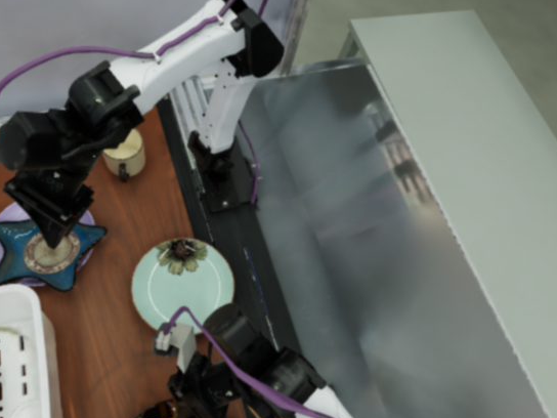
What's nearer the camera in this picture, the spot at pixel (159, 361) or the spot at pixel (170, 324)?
The spot at pixel (170, 324).
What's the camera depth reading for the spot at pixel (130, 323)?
31.1 in.
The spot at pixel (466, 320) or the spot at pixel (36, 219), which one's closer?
The spot at pixel (36, 219).
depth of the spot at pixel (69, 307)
30.6 in.
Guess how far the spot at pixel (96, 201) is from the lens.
34.7 in.
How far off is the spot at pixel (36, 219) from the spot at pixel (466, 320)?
35.4 in.
